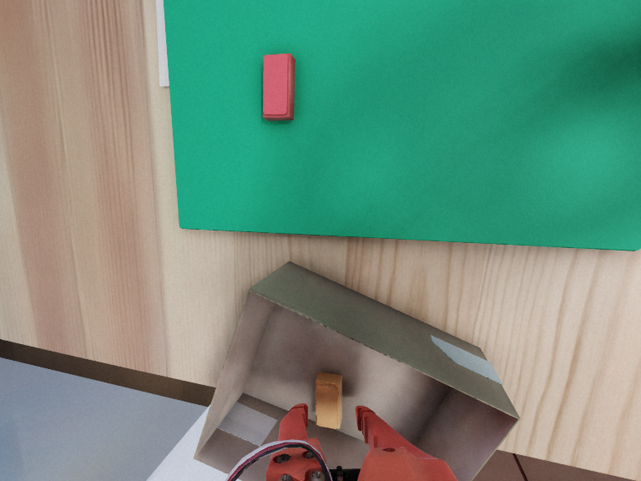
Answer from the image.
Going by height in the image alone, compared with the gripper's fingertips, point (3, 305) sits higher.
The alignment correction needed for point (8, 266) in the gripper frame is 28 cm to the left and 8 cm up.
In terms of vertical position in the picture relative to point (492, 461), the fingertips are further up.
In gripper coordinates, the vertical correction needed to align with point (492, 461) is 18 cm down.
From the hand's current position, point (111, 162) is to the left.
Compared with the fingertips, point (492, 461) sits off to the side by 23 cm to the right.
